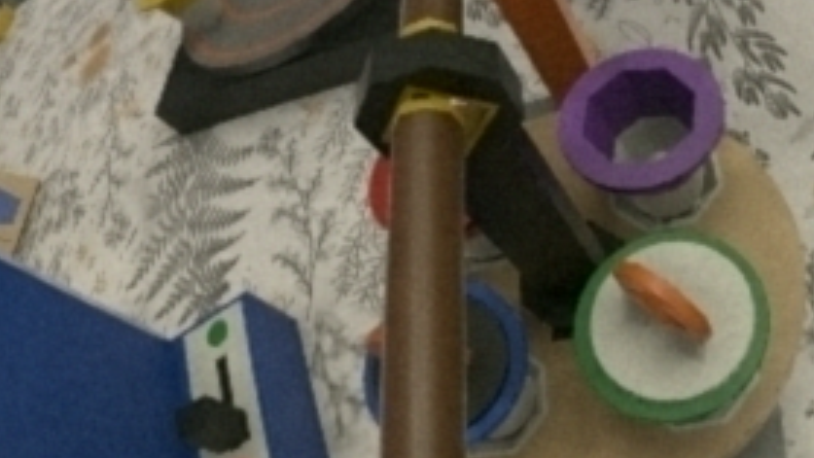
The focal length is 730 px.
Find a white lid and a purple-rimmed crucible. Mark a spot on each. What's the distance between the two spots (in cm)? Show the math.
White lid: at (646, 331), depth: about 15.7 cm
Purple-rimmed crucible: at (643, 150), depth: about 21.2 cm
Difference across the image: about 5.1 cm
Depth difference = 21.2 - 15.7 = 5.5 cm
Straight-line distance = sqrt(difference across the image^2 + depth difference^2) = sqrt(5.1^2 + 5.5^2) = 7.5 cm
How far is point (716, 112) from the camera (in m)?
0.174
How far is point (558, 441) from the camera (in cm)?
19.2
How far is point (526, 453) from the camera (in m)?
0.194
